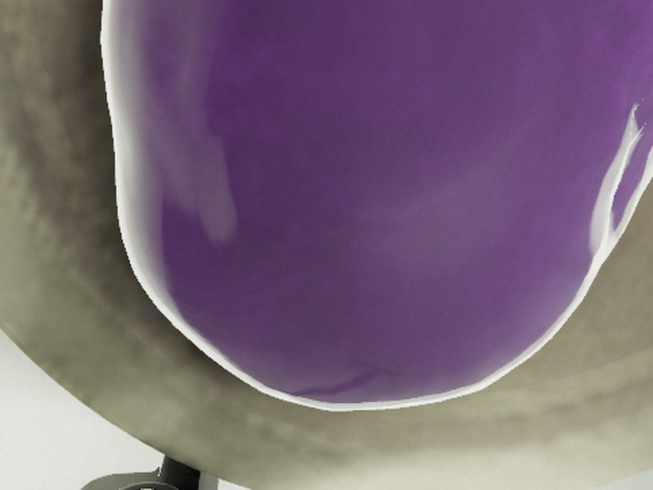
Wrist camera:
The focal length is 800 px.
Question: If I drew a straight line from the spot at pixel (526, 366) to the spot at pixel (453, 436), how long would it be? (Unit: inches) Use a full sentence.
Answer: distance from the spot at pixel (526, 366) to the spot at pixel (453, 436) is roughly 0.7 inches

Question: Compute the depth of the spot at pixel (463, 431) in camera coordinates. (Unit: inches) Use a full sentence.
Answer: The spot at pixel (463, 431) is at a depth of 5.0 inches.

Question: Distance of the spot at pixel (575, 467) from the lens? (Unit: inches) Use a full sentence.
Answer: The picture puts the spot at pixel (575, 467) at a depth of 5.1 inches.

